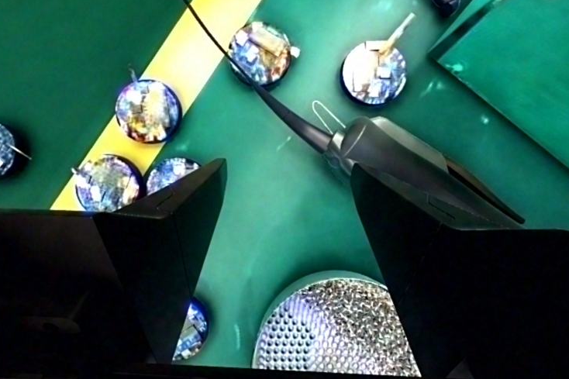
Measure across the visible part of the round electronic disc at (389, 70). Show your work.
Physical size ≈ 4.0 cm
Edge pixels: (371, 41), (401, 89)
Apparent size = √((401 − 371)² + (89 − 41)²) = 57 px
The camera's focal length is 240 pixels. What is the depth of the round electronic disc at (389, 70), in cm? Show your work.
Depth = focal length × physical size ÷ apparent size = 240 × 4.0 ÷ 57 = 16.8 cm
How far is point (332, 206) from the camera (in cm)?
17.4
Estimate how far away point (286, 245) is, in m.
0.17
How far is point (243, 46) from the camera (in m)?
0.17
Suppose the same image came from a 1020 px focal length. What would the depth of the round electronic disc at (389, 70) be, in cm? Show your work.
Depth = focal length × physical size ÷ apparent size = 1020 × 4.0 ÷ 57 = 71.6 cm
